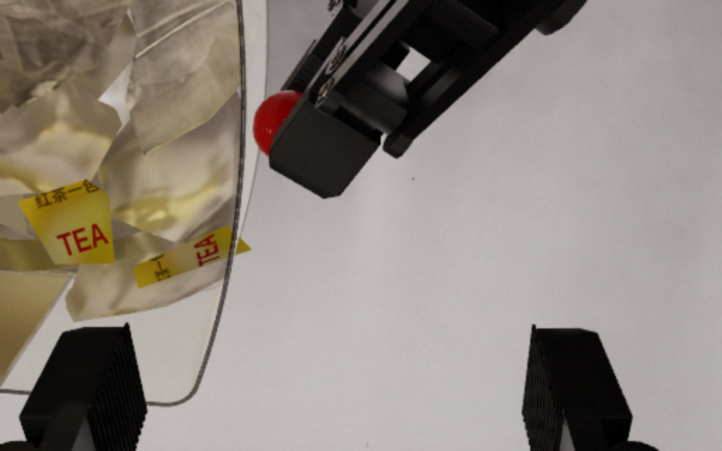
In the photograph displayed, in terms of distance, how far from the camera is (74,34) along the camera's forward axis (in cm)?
18.0

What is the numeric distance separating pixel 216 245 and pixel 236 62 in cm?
4.4

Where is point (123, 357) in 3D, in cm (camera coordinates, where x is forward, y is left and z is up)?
(11.1, 3.2, -1.8)

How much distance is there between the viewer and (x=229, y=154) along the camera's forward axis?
20.2 cm

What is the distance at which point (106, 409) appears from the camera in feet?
0.340

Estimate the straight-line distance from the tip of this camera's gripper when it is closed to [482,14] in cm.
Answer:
6.0

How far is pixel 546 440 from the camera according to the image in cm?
10.5

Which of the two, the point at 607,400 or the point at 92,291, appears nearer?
the point at 607,400

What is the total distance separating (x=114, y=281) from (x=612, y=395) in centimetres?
13.5

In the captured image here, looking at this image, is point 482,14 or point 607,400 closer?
point 607,400

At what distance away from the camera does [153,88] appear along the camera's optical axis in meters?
0.191

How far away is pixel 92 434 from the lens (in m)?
0.100

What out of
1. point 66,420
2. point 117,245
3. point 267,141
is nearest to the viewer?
point 66,420

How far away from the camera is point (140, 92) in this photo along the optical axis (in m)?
0.192

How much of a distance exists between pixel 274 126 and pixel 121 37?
0.052m

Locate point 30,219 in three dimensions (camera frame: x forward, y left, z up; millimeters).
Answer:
(193, 77, 1)

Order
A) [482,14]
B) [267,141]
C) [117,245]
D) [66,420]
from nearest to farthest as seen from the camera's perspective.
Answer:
[66,420], [482,14], [267,141], [117,245]

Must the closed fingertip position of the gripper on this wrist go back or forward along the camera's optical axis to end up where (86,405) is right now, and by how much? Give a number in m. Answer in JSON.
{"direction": "back", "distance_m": 0.020}

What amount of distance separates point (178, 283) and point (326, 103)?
8.2cm

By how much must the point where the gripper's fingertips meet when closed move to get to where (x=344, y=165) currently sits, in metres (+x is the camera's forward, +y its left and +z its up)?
(0.053, -0.001, 0.032)

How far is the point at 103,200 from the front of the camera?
19.4 cm

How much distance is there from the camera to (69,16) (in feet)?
0.581

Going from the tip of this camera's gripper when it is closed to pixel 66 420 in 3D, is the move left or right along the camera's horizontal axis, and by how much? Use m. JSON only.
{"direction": "left", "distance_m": 0.030}

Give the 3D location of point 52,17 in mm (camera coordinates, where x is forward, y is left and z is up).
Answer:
(176, 65, 44)

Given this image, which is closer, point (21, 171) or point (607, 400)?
point (607, 400)

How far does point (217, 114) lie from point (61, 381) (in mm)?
109

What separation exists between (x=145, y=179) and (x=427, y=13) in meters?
0.094
